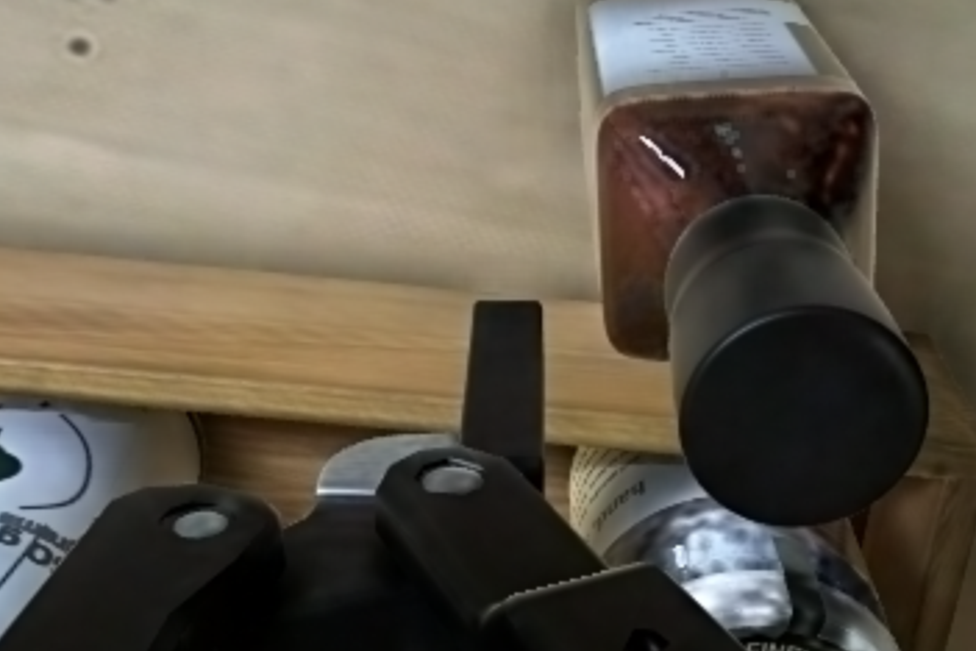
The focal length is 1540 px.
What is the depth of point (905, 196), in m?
0.313
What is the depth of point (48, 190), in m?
0.310
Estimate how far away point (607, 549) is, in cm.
27.4
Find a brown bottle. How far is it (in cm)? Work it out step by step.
Position in the image: (735, 93)
Edge pixels: (584, 171), (878, 145)
Size in the image = sqrt((878 - 584)^2 + (171 - 145)^2) = 295 px
Actual size: about 4.3 cm
Depth = focal length * actual size / size in the image = 1540 * 4.3 / 295 = 22.4 cm
